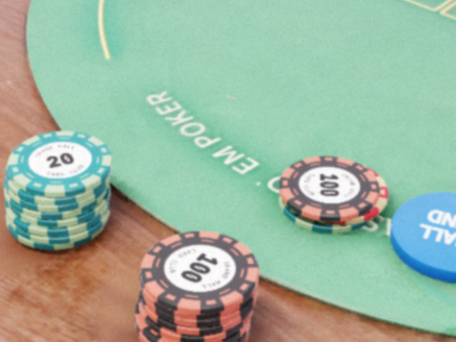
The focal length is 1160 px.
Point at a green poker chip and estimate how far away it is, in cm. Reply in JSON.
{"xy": [45, 169], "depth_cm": 43.9}
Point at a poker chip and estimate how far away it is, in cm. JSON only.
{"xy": [202, 284], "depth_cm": 38.4}
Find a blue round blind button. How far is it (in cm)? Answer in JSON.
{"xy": [453, 231], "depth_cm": 44.3}
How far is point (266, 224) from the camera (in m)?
0.455
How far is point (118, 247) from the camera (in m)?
0.448
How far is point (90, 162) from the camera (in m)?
0.443
